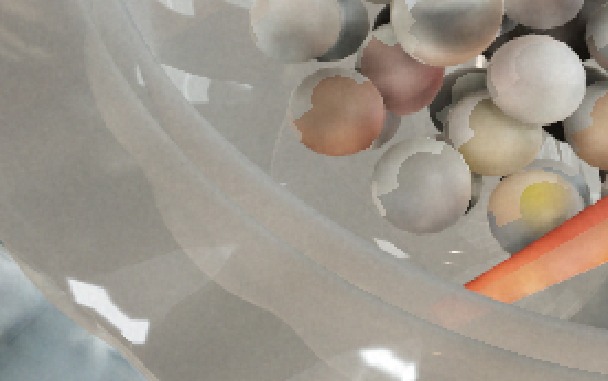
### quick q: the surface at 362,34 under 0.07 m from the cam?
No.

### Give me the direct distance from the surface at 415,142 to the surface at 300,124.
Roughly 0.020 m.

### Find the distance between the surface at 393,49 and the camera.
Roughly 0.165 m.

